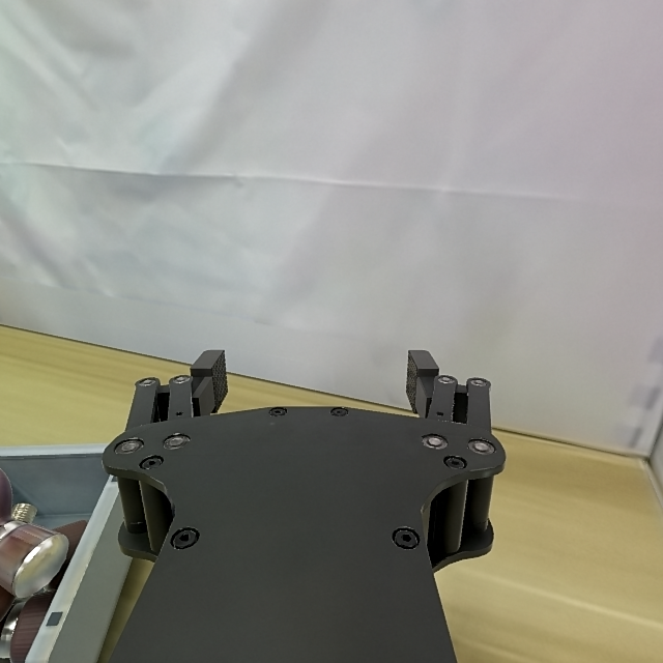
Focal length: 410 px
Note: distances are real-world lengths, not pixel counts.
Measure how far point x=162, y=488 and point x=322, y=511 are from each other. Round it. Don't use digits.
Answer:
Three centimetres.
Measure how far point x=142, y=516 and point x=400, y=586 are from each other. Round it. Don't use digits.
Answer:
Seven centimetres.
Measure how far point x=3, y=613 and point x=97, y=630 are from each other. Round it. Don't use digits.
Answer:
Five centimetres.
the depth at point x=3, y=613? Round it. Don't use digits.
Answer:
Twenty-four centimetres.
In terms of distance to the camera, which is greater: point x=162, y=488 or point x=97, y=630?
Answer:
Point x=97, y=630.
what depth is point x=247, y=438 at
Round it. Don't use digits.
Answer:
Ten centimetres.
